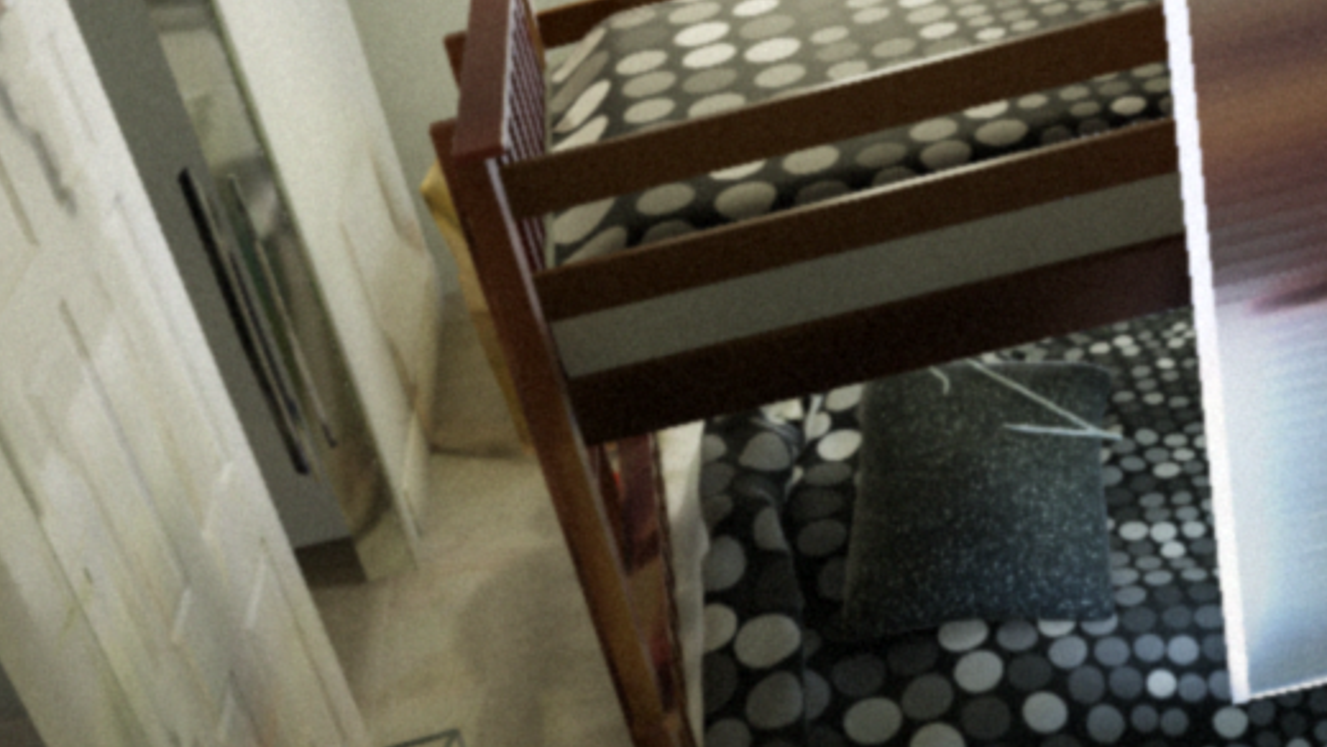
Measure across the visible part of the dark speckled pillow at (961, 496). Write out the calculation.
Actual span ≈ 41.1 cm
Edge pixels: (856, 505), (1104, 485)
Span in pixels = √((1104 − 856)² + (505 − 485)²) = 249 px
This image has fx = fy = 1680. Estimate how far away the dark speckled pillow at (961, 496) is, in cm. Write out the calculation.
Distance from the camera = focal length × actual span ÷ span in pixels = 1680 × 41.1 ÷ 249 = 277.3 cm
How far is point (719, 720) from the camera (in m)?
2.608
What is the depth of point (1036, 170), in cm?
203.0
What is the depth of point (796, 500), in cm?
303.1
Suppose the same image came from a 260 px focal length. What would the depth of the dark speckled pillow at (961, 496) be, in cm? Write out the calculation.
Distance from the camera = focal length × actual span ÷ span in pixels = 260 × 41.1 ÷ 249 = 42.9 cm
